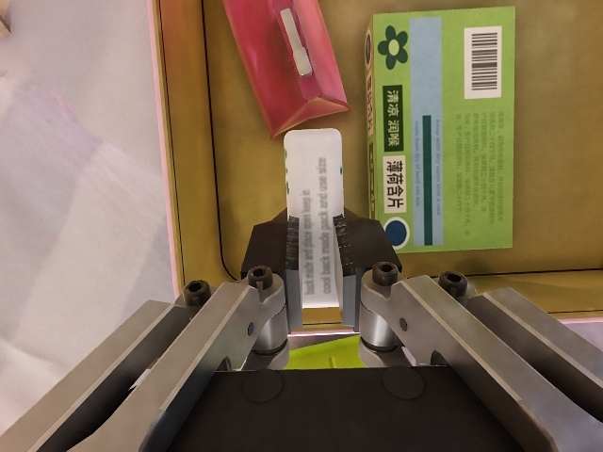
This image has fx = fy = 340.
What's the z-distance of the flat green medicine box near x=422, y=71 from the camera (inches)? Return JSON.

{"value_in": 6.6}

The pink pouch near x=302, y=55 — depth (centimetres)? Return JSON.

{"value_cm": 13.0}

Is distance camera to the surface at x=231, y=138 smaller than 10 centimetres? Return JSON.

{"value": false}

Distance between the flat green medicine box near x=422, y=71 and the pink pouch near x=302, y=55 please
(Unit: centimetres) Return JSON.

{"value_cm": 7.1}

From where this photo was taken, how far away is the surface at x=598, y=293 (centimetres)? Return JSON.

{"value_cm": 16.2}

